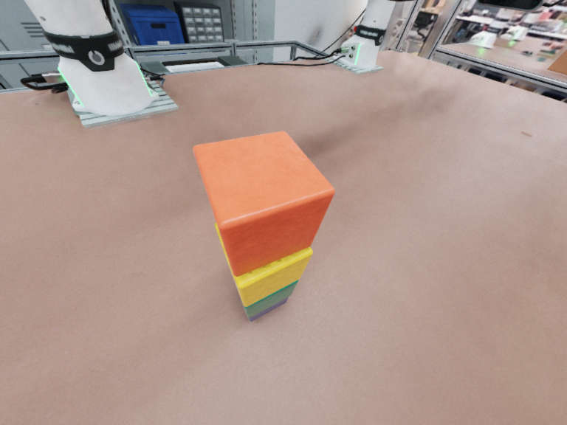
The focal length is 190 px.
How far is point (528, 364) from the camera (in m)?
0.226
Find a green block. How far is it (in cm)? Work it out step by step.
Position in the image: (280, 294)
Edges: (245, 312), (293, 289)
Apparent span = sqrt((293 - 245)^2 + (312 - 289)^2) = 53 px
Physical span: about 4.8 cm
Depth = focal length * physical span / apparent span = 190 * 4.8 / 53 = 17.2 cm
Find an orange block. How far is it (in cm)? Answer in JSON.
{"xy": [249, 208], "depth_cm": 6.8}
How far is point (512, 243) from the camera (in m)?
0.339
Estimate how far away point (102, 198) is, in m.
0.313
